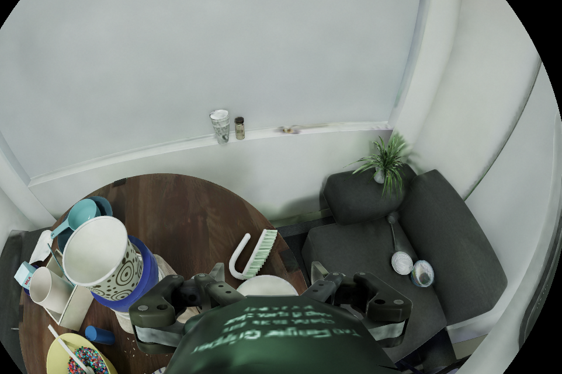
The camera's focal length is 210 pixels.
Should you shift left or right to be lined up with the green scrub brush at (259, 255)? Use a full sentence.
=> The side of the gripper that the green scrub brush at (259, 255) is on is the left.
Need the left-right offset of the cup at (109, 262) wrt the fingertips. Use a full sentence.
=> The left/right displacement of the cup at (109, 262) relative to the tool tip is 20.7 cm to the left.
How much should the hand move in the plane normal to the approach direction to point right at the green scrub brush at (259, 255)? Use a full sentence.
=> Aligning the claw with the green scrub brush at (259, 255) in the end effector's frame takes 1.1 cm to the left and 3.8 cm down.
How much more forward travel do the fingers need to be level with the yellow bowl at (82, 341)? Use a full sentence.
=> Along the tool axis, the yellow bowl at (82, 341) sits beyond the tool tip by 2.8 cm.
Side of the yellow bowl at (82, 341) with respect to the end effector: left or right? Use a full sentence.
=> Relative to my fingers, the yellow bowl at (82, 341) is on my left.
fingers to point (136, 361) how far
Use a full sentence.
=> Point (136, 361) is located 33.1 cm from the end effector's fingertips.
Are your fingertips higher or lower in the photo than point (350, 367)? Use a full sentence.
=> In the photo, the fingertips appear higher than point (350, 367).
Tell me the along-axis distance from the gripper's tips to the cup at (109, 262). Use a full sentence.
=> The axial distance from the jaws to the cup at (109, 262) is 3.1 cm.
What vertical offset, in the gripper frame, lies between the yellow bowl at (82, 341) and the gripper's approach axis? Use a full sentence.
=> The end-effector-frame vertical offset from the gripper line to the yellow bowl at (82, 341) comes out to 19.6 cm down.
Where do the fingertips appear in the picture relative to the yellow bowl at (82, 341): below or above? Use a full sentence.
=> In the picture, the fingertips are above the yellow bowl at (82, 341).
